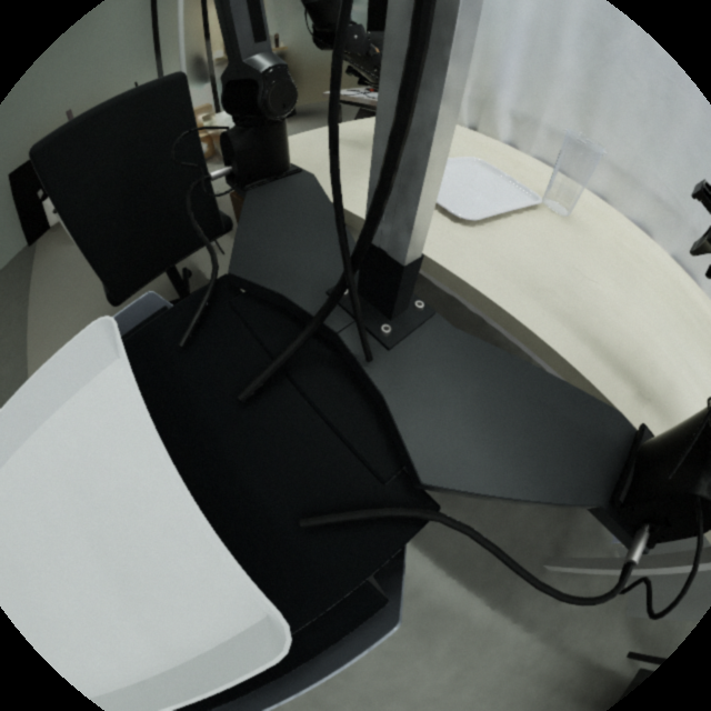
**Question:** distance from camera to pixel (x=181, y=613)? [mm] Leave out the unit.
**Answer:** 128

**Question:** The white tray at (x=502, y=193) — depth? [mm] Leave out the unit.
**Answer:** 453

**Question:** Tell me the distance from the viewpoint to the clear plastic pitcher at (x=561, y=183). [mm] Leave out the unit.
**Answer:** 397

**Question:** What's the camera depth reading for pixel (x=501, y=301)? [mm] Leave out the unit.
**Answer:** 308

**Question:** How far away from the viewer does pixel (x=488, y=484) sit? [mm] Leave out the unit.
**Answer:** 177

